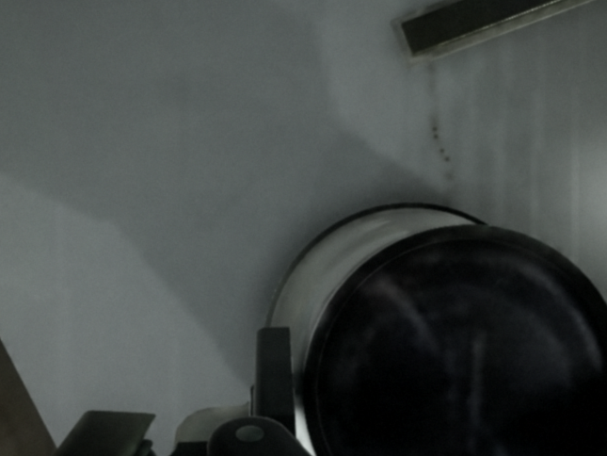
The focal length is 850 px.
I need the depth offset of point column 45, row 378 relative to point column 592, row 291, please. In cm, please. Roughly is fine.
Answer:
Around 8 cm
Who is nearer to the camera, point column 108, row 63 or point column 285, row 330?
Answer:
Point column 285, row 330
How far back from the lens is point column 388, row 62? In cm, please. Roughly is fine.
Answer:
Around 23 cm
